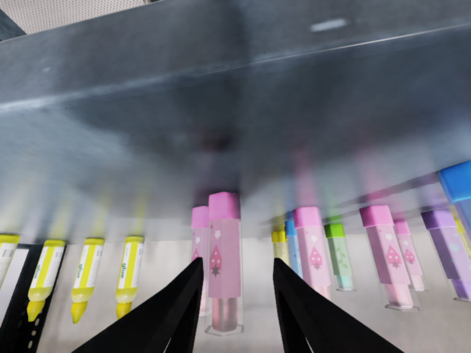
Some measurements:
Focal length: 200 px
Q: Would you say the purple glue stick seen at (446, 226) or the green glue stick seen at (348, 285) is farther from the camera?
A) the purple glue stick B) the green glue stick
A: B) the green glue stick
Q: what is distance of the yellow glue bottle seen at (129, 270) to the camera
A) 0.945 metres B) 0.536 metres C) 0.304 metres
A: C) 0.304 metres
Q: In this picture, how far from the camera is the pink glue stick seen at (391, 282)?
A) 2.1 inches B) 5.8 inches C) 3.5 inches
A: B) 5.8 inches
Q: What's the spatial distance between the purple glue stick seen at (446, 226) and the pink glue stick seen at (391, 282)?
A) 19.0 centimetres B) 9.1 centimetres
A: B) 9.1 centimetres
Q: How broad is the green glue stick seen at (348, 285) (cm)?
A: 2.3 centimetres.
